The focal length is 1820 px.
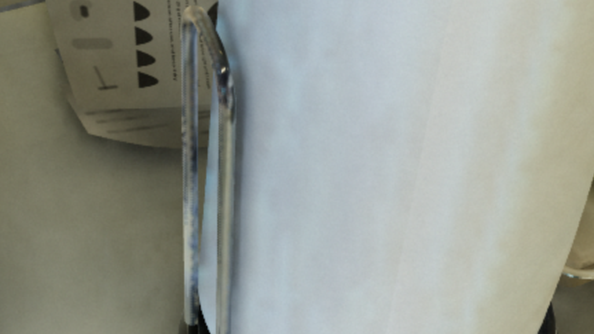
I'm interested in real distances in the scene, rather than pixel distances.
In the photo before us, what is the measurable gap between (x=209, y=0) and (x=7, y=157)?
5.45 inches

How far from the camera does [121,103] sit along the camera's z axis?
2.854 ft

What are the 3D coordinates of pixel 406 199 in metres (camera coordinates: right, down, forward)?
(0.037, 0.011, 0.612)

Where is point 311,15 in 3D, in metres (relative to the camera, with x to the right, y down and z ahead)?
(0.005, -0.047, 0.571)

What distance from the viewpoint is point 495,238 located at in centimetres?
63.5

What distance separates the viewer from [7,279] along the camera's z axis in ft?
2.670

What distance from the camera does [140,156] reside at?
871 mm

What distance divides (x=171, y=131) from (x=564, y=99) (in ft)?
1.013

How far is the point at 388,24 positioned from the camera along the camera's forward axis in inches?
21.91

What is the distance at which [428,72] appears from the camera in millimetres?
568

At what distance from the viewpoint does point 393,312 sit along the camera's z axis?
25.81 inches

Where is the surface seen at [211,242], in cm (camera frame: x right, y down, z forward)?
(-3.3, 2.9, 71.0)

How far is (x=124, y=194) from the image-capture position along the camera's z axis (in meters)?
0.854

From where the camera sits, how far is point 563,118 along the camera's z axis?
601mm

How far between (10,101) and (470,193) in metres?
0.346
